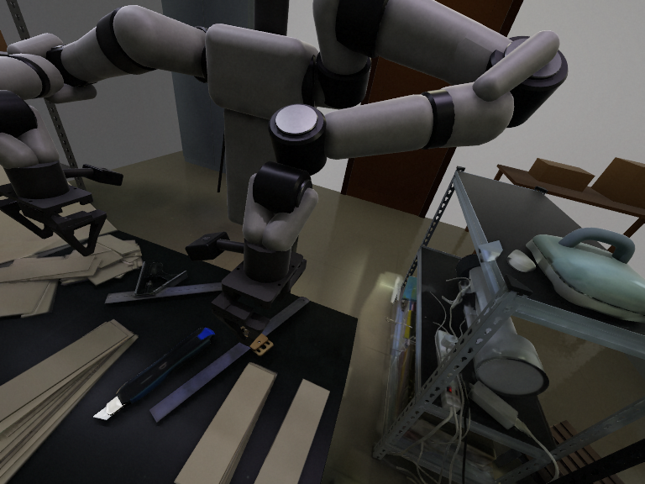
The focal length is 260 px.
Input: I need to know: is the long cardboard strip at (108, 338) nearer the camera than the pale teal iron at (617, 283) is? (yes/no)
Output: Yes
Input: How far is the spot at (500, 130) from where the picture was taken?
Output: Approximately 11.8 in
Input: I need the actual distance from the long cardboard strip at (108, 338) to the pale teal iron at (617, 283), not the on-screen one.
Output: Approximately 36.5 in
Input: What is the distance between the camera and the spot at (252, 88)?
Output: Approximately 18.3 in
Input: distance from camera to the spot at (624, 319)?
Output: Approximately 19.4 in
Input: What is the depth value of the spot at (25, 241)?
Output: Approximately 23.5 in
